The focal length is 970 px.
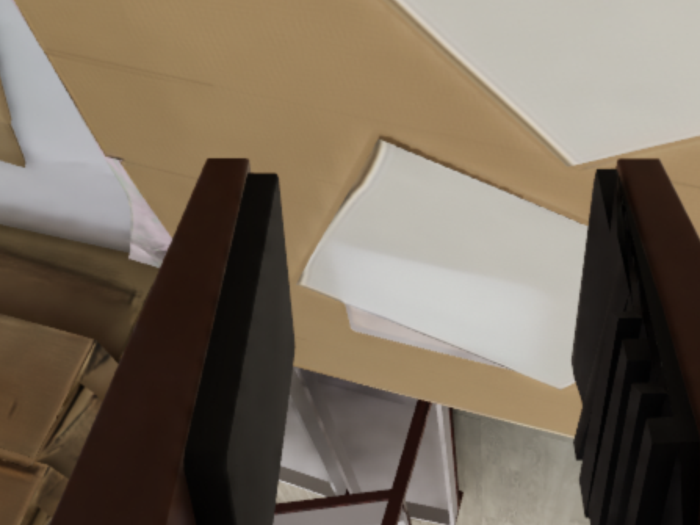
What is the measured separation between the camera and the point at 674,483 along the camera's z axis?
71mm

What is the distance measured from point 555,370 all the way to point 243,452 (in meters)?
0.432

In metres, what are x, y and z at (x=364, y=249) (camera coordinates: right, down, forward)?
(0.007, -0.006, 0.440)

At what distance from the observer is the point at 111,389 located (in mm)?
74

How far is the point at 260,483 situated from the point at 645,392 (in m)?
0.035

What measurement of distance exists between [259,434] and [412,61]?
0.786 feet

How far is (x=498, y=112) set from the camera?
12.54 inches

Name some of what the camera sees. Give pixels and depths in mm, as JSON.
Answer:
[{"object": "white sheet", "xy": [461, 259], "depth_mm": 417}]

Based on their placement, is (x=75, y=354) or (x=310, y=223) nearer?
(x=310, y=223)

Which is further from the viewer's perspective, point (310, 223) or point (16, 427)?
point (16, 427)

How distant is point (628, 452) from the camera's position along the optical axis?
76 mm

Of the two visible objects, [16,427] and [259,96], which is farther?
[16,427]

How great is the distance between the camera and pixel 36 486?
0.540 meters

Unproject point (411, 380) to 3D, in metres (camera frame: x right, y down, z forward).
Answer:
(0.036, 0.069, 0.573)

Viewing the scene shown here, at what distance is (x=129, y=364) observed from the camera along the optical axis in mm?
76

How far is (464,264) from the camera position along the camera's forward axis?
0.420 m

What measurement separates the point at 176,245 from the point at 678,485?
4.6 centimetres

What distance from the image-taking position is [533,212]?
36.5 centimetres
